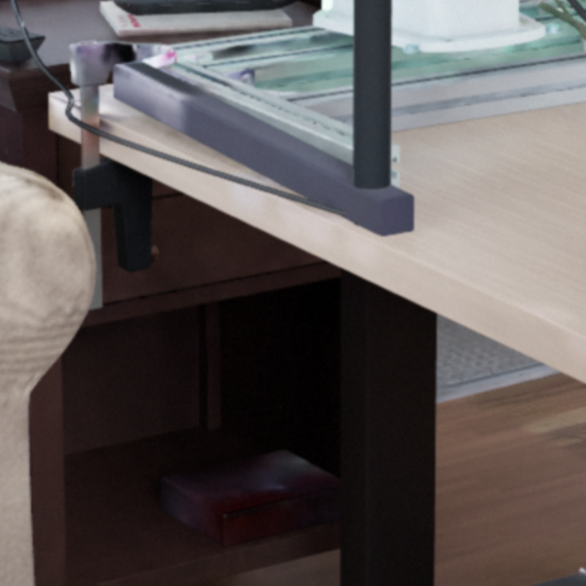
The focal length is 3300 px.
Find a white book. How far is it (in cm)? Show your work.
Pixel: (201, 20)
Endpoints: (106, 18), (291, 26)
Span in the image = sqrt((291 - 106)**2 + (26 - 18)**2) = 185 px
Real span ~ 19.7 cm
Depth = focal length * real span / span in the image = 3300 * 19.7 / 185 = 351.4 cm
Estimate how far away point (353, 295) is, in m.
3.13
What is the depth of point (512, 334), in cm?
240.0
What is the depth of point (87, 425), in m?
3.81
